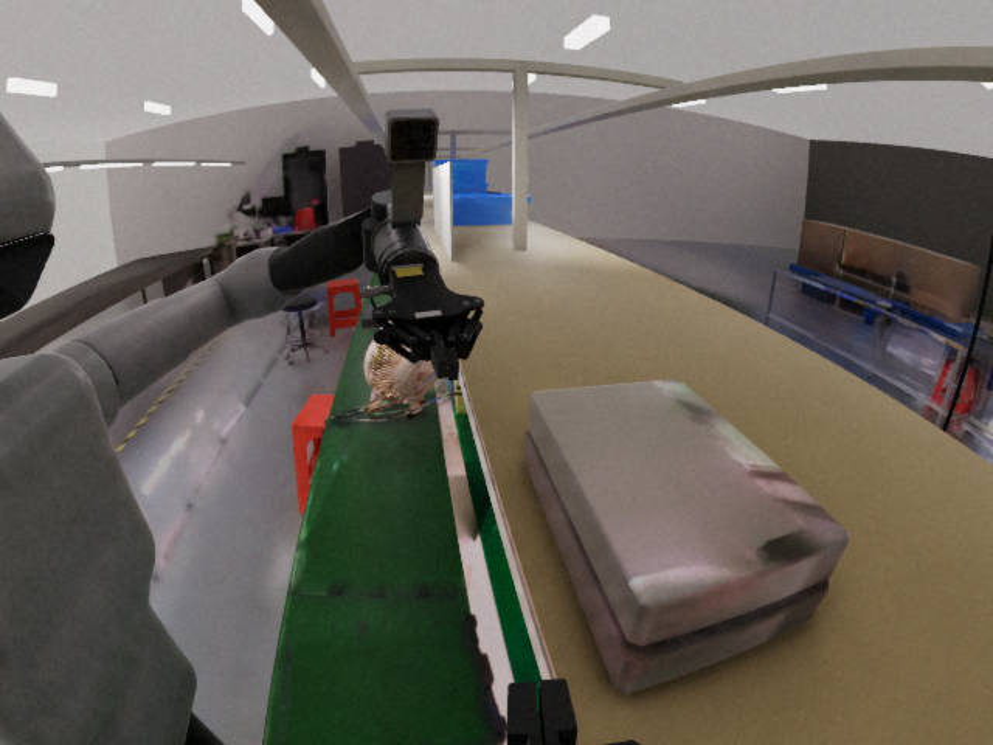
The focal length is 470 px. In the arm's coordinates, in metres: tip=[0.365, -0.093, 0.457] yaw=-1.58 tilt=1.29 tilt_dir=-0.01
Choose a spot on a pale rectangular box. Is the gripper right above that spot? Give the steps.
Pale rectangular box: pixel (748, 629)
Where the gripper would land: below the picture
Error right in the picture ≈ 0.103 m
Error up in the picture ≈ 0.043 m
Picture right, in the arm's axes = (cos(yaw), sin(yaw)) = (cos(-1.58), sin(-1.58)) = (-0.009, -1.000)
Picture up, in the arm's axes = (-sin(yaw), cos(yaw)) = (1.000, -0.009)
Move = error right · picture right + error up · picture up = 0.103 · (-0.009, -1.000) + 0.043 · (1.000, -0.009) = (0.042, -0.103) m
Goal = tip + move = (0.365, -0.093) + (0.042, -0.103) = (0.407, -0.196) m
Distance to move = √(0.042² + (-0.103)²) = 0.111 m
Lined up (within 0.02 m)? 0.111 ≥ 0.02, so no
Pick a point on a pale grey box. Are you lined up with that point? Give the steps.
Pale grey box: pixel (671, 498)
Where the gripper would land: below the picture
Error right in the picture ≈ 0.073 m
Error up in the picture ≈ 0.103 m
Picture right, in the arm's axes = (cos(yaw), sin(yaw)) = (cos(-1.58), sin(-1.58)) = (-0.009, -1.000)
Picture up, in the arm's axes = (-sin(yaw), cos(yaw)) = (1.000, -0.009)
Move = error right · picture right + error up · picture up = 0.073 · (-0.009, -1.000) + 0.103 · (1.000, -0.009) = (0.102, -0.074) m
Goal = tip + move = (0.365, -0.093) + (0.102, -0.074) = (0.467, -0.167) m
Distance to move = √(0.102² + (-0.074)²) = 0.126 m
Lined up (within 0.02 m)? 0.126 ≥ 0.02, so no
